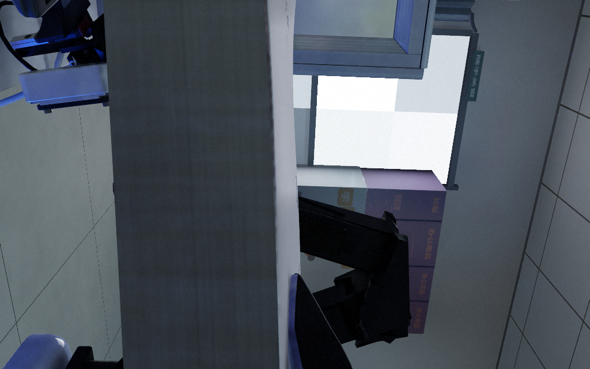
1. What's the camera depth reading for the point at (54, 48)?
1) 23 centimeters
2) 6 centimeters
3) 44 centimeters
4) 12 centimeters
3
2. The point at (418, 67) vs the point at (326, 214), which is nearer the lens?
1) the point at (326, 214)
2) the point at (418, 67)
1
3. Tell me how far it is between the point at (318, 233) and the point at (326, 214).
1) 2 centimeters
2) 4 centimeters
1
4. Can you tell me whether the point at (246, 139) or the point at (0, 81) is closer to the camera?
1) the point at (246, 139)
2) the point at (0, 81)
1
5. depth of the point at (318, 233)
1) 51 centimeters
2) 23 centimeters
1
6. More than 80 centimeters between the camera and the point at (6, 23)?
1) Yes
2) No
2
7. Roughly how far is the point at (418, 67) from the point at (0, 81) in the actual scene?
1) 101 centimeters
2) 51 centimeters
2
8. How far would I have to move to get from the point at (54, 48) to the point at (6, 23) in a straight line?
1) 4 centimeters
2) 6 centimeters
2
